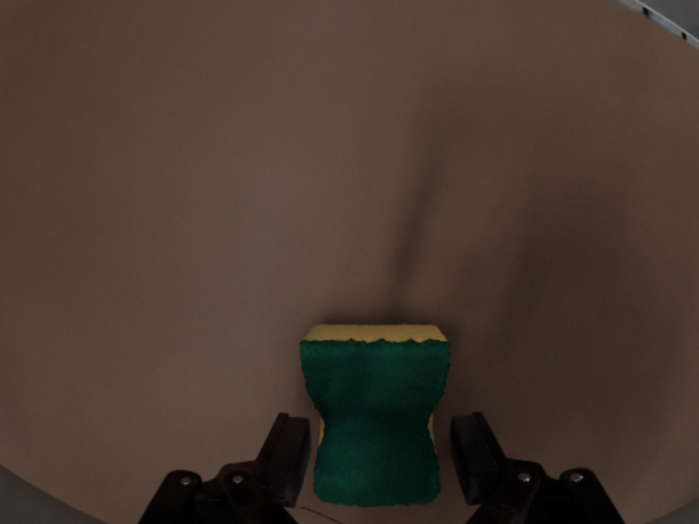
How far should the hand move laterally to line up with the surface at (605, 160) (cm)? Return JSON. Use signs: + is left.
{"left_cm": -13.0}
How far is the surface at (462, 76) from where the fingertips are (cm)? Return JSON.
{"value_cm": 18.4}
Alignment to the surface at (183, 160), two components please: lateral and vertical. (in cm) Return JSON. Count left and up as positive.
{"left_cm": 10.8, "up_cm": 13.6}
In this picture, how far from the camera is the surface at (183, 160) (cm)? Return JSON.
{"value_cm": 18.4}
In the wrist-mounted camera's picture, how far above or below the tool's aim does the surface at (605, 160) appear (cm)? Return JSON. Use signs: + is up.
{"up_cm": 13.7}
